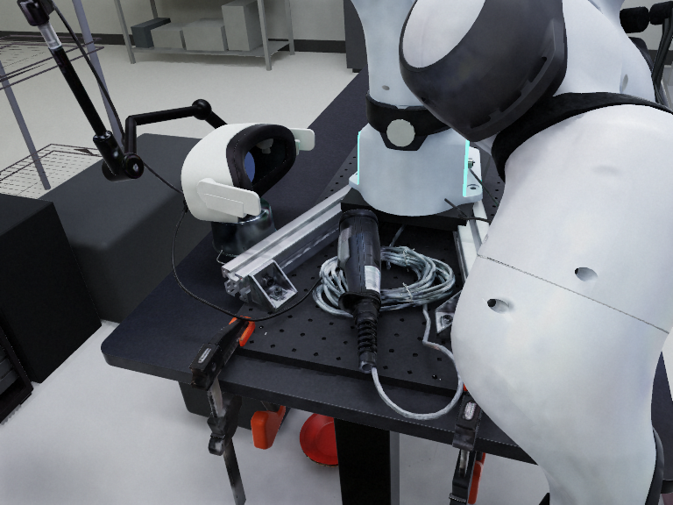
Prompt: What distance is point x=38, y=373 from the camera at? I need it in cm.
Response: 156.3

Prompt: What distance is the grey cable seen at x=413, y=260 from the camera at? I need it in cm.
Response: 69.1

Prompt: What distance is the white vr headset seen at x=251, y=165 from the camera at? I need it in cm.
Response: 79.7

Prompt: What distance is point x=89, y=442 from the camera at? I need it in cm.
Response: 140.1

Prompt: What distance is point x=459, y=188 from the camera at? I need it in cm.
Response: 72.2

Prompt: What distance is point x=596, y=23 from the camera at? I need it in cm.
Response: 32.7

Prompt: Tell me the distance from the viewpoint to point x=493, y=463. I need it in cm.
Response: 127.9

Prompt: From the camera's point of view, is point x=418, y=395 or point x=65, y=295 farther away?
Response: point x=65, y=295

